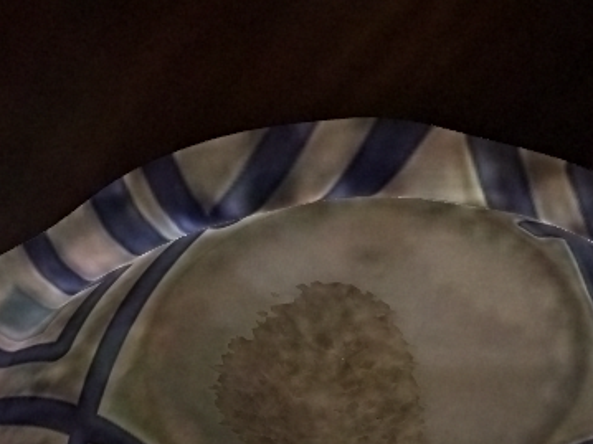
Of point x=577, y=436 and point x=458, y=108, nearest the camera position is point x=458, y=108.
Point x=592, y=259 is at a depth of 4 in.
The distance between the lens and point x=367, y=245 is 5 in.
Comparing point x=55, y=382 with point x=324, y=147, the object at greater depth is point x=55, y=382.
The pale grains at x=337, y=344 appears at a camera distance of 5 in.
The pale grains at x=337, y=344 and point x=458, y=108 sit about 2 in from each other.
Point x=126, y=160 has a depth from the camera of 4 in.
